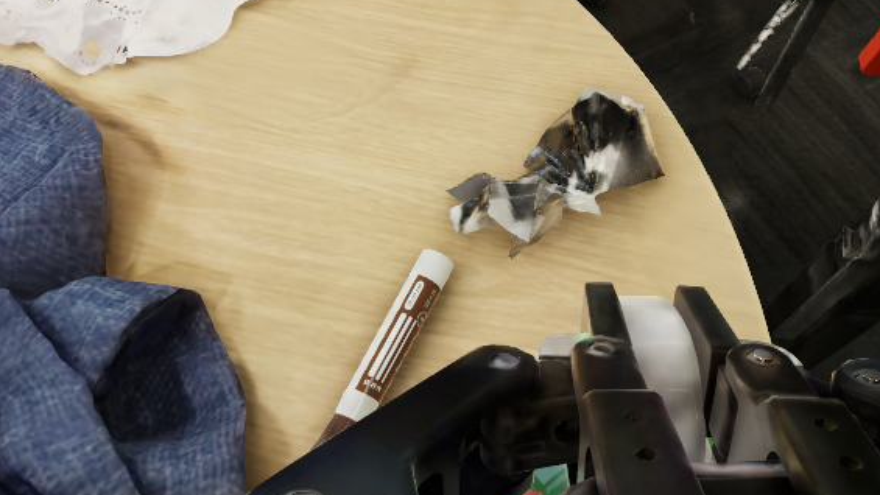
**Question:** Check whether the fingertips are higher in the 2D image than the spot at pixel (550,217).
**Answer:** no

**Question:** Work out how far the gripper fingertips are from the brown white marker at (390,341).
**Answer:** approx. 16.8 cm

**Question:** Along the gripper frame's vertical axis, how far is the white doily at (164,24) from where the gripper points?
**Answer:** 7.6 cm up

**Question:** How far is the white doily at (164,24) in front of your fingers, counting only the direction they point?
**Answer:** approx. 28.2 cm

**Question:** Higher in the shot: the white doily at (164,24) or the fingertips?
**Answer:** the white doily at (164,24)

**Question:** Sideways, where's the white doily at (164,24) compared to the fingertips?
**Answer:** 26.3 cm left

